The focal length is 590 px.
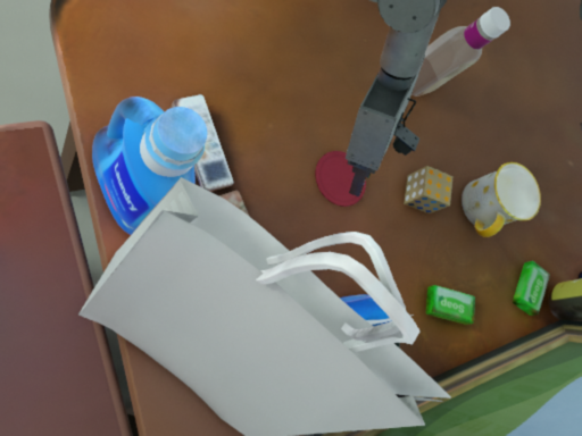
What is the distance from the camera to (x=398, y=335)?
1.339 feet

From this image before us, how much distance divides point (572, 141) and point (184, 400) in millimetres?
915

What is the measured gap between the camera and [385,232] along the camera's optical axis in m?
0.931

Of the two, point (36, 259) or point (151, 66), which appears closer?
point (36, 259)

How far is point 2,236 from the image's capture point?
2.439ft

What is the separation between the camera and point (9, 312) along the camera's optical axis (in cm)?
72.6

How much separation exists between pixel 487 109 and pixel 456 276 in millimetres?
340

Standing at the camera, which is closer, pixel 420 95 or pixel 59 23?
pixel 59 23

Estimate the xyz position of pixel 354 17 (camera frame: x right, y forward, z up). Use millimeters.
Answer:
(109, 1013, 346)

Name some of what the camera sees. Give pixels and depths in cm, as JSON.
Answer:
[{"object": "white paper gift bag", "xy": [276, 328], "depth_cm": 50.5}, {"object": "white mug", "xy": [509, 193], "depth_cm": 102.2}, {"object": "puzzle cube", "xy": [421, 194], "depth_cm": 92.0}, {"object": "plastic drink bottle", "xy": [441, 61], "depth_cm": 94.0}, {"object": "small green package", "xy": [537, 283], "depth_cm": 101.6}]

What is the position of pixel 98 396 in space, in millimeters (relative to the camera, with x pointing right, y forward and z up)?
(-244, 745, -227)

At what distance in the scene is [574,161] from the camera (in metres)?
1.172

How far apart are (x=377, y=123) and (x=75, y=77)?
0.404 m

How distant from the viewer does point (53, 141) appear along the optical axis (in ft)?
2.636

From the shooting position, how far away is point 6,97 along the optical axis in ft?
4.763

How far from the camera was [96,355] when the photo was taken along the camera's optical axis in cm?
75.6

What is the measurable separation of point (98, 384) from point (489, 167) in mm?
747

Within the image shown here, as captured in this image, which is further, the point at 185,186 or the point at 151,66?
the point at 151,66
